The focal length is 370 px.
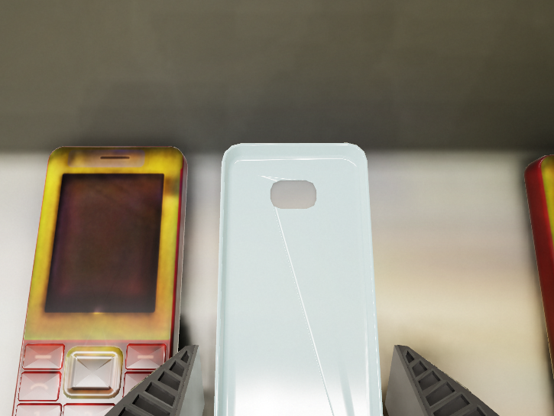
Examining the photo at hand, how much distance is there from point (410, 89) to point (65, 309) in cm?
17.1

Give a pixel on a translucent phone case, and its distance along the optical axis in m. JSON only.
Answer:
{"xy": [289, 309], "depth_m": 0.147}

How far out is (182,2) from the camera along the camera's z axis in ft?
0.589

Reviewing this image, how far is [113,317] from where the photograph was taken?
0.135 m

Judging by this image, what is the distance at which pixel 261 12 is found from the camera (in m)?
0.178

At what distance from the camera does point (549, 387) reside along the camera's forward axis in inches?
5.60

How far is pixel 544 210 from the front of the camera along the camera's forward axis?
0.145m

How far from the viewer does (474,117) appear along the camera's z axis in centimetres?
16.7

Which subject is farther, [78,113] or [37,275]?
[78,113]

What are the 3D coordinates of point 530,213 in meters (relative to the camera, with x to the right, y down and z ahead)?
(0.105, 0.002, 0.153)

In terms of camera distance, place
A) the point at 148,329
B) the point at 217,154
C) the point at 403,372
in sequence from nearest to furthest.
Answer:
the point at 403,372
the point at 148,329
the point at 217,154

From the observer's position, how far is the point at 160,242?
14.1cm

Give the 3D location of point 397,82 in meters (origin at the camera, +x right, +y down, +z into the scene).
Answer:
(0.056, -0.058, 0.170)

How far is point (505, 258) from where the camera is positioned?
153 mm

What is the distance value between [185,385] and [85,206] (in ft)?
0.264

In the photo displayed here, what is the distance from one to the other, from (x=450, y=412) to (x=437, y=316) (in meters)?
0.052

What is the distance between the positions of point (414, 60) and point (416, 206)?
0.232ft

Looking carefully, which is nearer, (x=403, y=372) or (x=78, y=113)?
(x=403, y=372)
